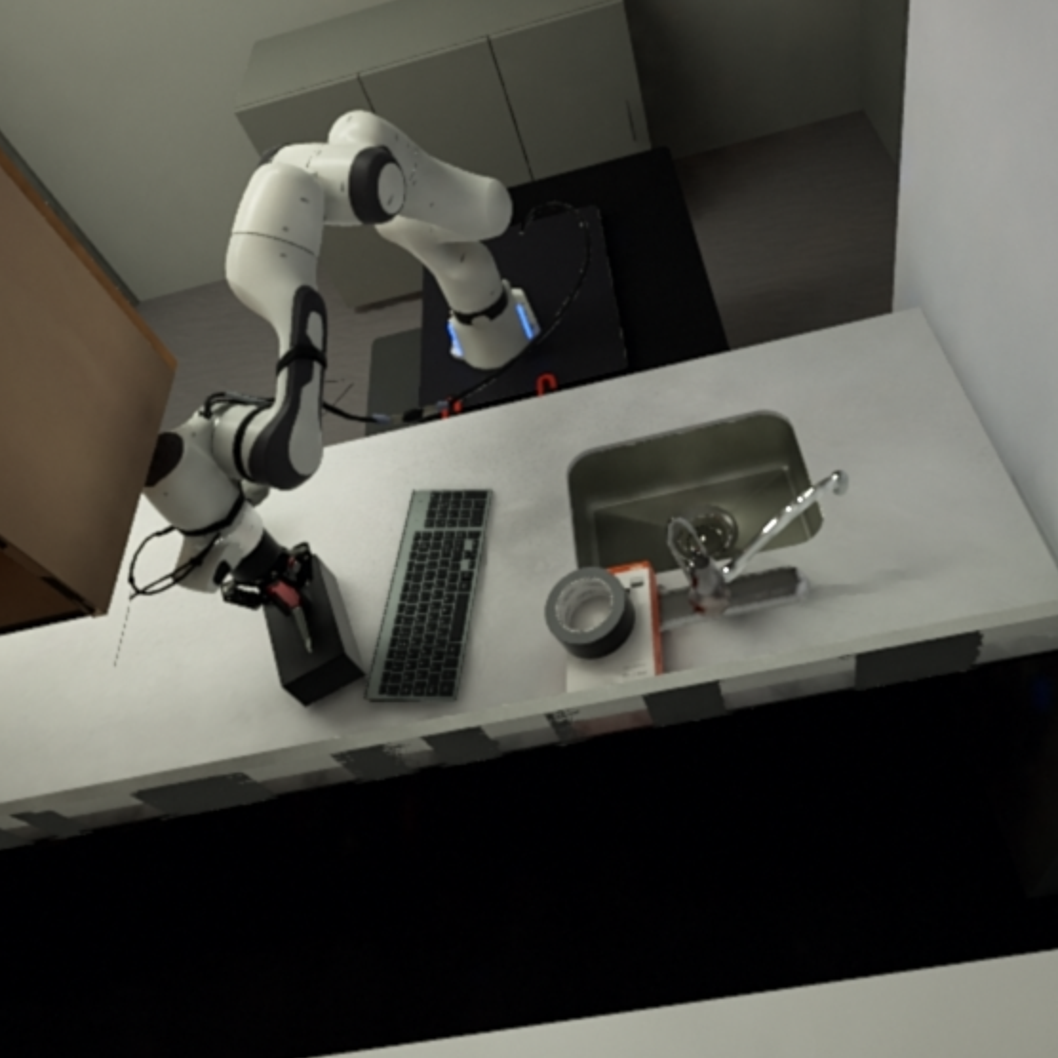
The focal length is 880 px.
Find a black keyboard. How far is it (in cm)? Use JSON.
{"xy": [442, 598], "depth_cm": 135.0}
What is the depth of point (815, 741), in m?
1.943
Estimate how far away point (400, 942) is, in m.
1.889
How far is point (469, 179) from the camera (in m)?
1.475
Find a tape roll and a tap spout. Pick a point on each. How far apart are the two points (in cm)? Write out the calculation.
Tape roll: at (588, 644), depth ≈ 115.2 cm
Tap spout: at (836, 482), depth ≈ 116.4 cm
Gap in the image plane ≈ 38.9 cm
Depth gap = 116.4 - 115.2 = 1.2 cm
Total distance = √(gap in the image plane² + depth gap²) = √(38.9² + 1.2²) = 38.9 cm
